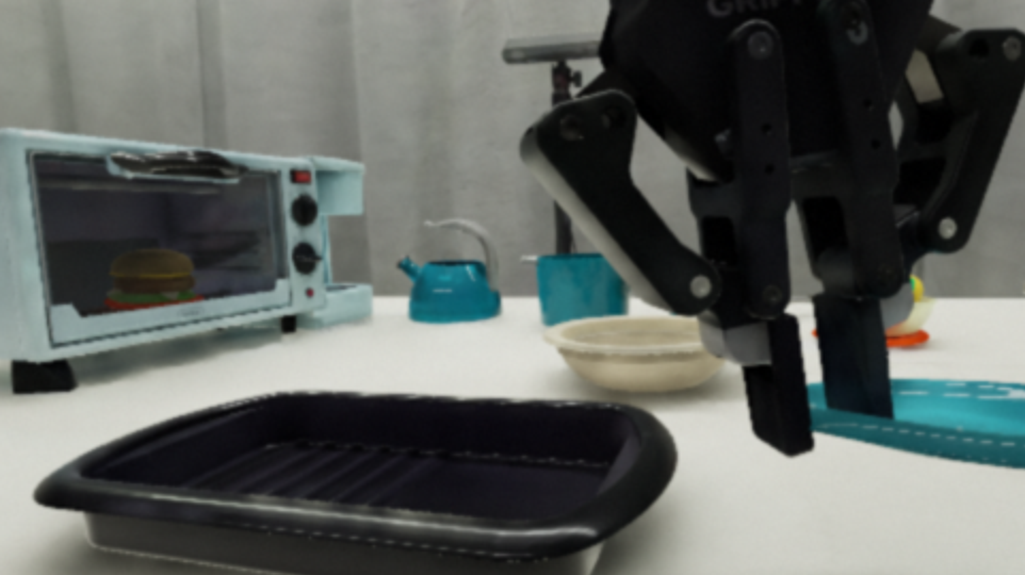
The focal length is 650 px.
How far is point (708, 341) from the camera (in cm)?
17.3
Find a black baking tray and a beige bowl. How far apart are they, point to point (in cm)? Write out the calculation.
Black baking tray: at (286, 456), depth ~ 35.1 cm
Beige bowl: at (629, 350), depth ~ 43.1 cm
Difference in the image plane ~ 19.9 cm
Depth difference = 43.1 - 35.1 = 8.0 cm
Distance = sqrt(difference in the image plane**2 + depth difference**2) = sqrt(19.9**2 + 8.0**2) = 21.4 cm
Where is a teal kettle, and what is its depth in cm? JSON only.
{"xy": [433, 297], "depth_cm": 81.3}
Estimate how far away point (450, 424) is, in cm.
34.7
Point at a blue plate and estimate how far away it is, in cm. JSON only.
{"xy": [994, 424], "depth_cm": 19.2}
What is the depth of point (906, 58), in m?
0.162
